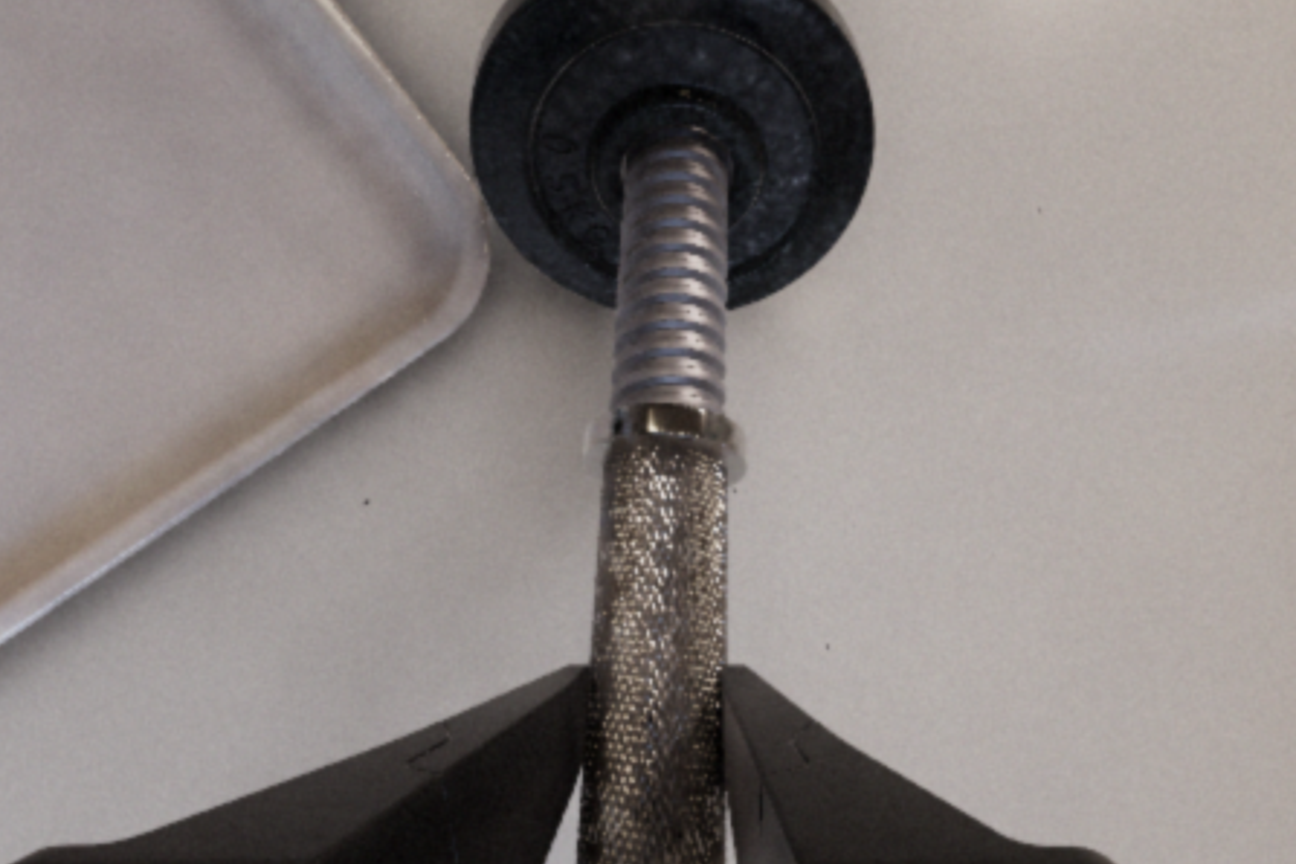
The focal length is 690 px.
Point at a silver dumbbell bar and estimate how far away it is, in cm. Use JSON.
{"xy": [668, 694], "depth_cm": 11.4}
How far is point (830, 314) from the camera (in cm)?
23.0
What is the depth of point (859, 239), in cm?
23.3
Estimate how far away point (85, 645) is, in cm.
16.8
